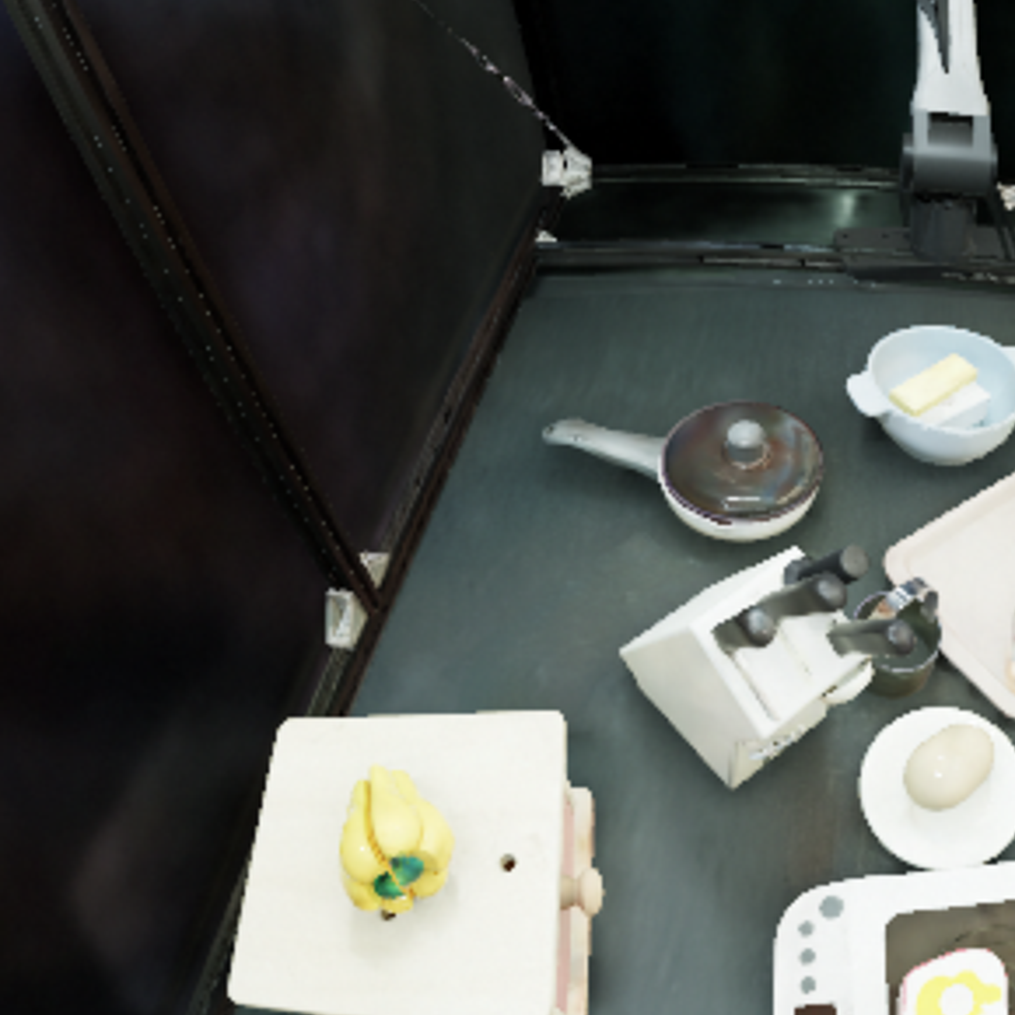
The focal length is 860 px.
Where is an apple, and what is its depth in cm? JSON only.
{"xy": [932, 1006], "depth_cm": 31.5}
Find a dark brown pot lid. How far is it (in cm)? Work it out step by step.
Pixel: (726, 484)
Endpoints: (661, 463), (821, 463)
Size in pixels = 821 - 661 = 160 px
Real size ≈ 11.0 cm
Distance from the camera = focal length * real size / size in pixels = 860 * 11.0 / 160 = 59.1 cm
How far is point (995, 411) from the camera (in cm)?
56.7
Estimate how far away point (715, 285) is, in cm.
75.3
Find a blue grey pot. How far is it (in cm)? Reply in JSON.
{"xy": [950, 449], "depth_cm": 53.3}
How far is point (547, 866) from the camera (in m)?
0.357
